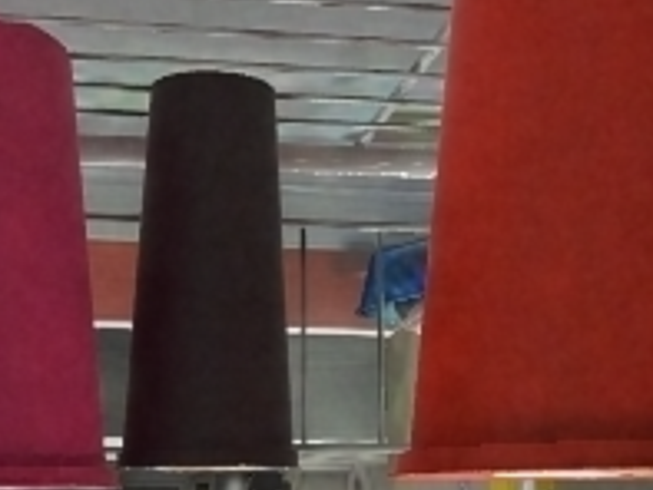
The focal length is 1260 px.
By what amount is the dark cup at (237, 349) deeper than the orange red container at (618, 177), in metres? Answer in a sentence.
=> Subtracting the depth of the orange red container at (618, 177) from that of the dark cup at (237, 349) gives 0.126 meters.
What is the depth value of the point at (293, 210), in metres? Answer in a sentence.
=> Along the camera's viewing axis, the point at (293, 210) is 1.849 meters out.
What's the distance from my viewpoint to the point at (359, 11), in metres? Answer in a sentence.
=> From where the picture was taken, the point at (359, 11) is about 1.136 meters away.
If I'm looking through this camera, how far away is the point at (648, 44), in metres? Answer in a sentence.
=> The scene depth at the point at (648, 44) is 0.218 meters.
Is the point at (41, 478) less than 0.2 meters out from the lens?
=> No
